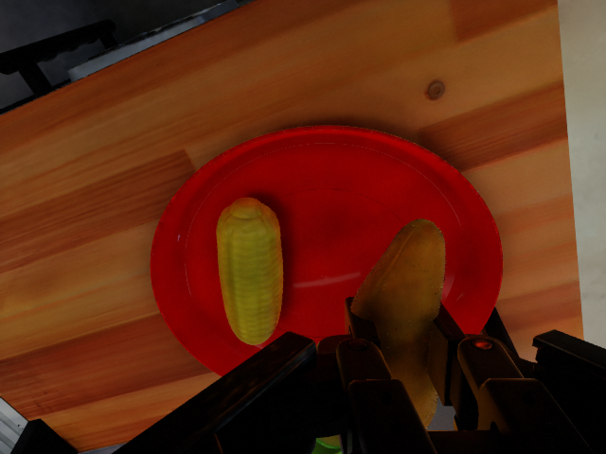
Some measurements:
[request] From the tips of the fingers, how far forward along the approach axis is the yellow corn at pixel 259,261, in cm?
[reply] 4.7
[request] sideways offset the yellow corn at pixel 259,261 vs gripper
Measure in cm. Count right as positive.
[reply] -5.5
